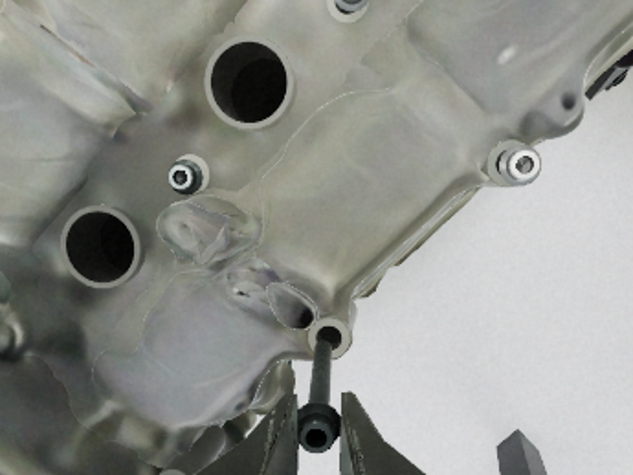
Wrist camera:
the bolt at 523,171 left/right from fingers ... right by 5.9 centimetres
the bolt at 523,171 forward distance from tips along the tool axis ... 6.3 centimetres
